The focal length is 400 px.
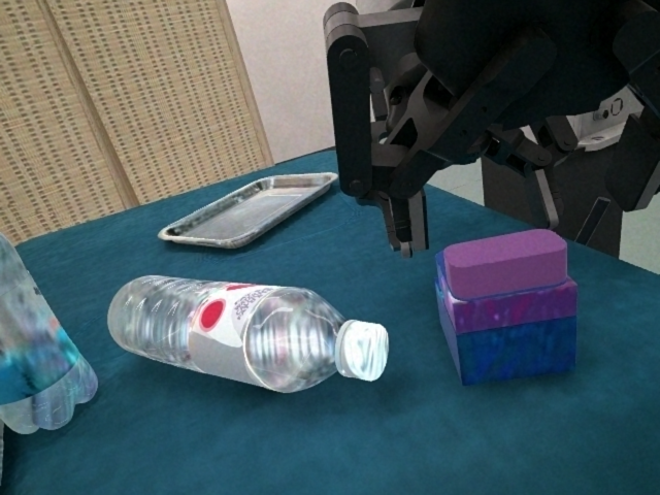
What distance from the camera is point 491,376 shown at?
22.8 centimetres

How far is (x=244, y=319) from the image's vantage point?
0.776 ft

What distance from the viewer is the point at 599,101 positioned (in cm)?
13.1

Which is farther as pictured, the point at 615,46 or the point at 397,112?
the point at 397,112

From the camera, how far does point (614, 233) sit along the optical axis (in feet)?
2.011

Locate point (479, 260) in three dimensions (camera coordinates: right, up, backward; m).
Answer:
(0.076, -0.007, -0.204)

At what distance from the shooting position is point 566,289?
202 millimetres

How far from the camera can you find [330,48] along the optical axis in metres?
0.111

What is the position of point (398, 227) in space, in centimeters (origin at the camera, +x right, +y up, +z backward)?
(3.0, 0.9, -17.7)

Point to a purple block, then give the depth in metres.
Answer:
[475,263], 0.202 metres

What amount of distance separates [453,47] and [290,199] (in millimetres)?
538

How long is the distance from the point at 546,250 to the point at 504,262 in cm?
2.1

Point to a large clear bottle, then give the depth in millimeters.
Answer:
[265, 332], 226 millimeters

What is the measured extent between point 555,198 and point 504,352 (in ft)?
0.355

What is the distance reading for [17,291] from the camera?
0.821 ft

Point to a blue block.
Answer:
(538, 350)

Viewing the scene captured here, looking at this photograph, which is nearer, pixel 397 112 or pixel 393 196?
pixel 393 196

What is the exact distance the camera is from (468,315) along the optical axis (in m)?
0.211

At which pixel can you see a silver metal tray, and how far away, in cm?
(268, 207), 62.9 cm

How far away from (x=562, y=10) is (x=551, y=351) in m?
0.174
